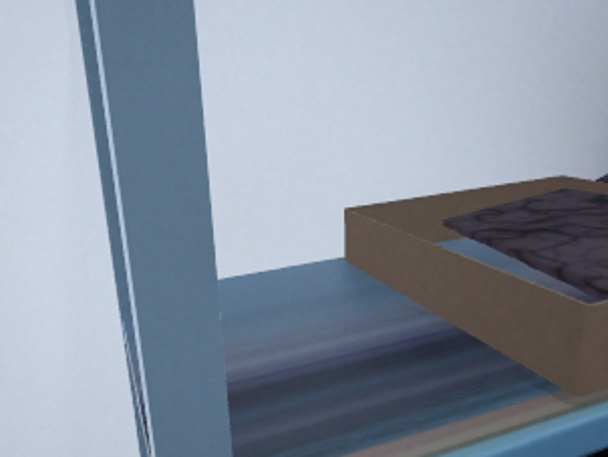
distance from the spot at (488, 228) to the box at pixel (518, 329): 17.8 centimeters.
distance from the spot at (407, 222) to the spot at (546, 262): 19.1 centimeters.
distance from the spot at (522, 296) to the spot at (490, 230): 17.0 centimeters.
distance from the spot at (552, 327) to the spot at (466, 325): 7.8 centimeters.
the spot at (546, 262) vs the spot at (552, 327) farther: The spot at (546, 262).
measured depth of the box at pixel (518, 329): 35.1 centimeters.
